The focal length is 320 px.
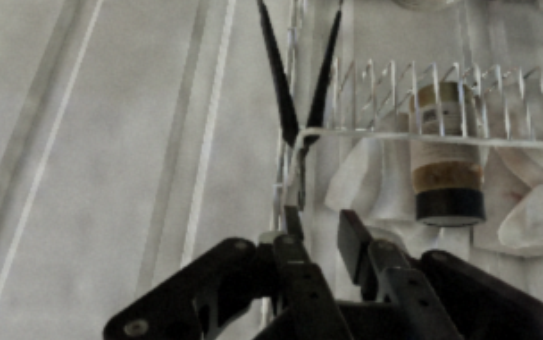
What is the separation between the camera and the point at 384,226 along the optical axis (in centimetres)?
29.3

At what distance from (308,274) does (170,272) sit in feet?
0.798

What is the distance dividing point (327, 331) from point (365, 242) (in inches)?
2.59

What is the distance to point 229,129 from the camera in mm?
346

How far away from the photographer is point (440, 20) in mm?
394

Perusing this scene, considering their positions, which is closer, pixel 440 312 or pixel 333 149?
pixel 440 312

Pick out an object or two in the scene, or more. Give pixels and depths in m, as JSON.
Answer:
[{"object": "clear container", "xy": [402, 2], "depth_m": 0.377}]

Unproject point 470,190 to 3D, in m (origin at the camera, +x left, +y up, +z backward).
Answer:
(-0.129, -0.014, -0.208)

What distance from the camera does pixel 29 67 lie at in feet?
1.268

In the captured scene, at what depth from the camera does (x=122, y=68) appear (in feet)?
1.262

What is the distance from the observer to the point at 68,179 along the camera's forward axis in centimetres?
33.4

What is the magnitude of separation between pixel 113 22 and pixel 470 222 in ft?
1.470

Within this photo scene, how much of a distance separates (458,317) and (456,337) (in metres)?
0.053

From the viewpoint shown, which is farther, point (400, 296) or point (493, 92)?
point (493, 92)

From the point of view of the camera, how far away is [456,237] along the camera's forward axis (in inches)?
9.59

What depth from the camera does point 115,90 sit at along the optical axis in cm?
37.4

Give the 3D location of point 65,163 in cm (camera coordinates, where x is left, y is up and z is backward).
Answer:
(22.1, 0.5, -34.1)

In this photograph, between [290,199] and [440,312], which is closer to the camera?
[440,312]
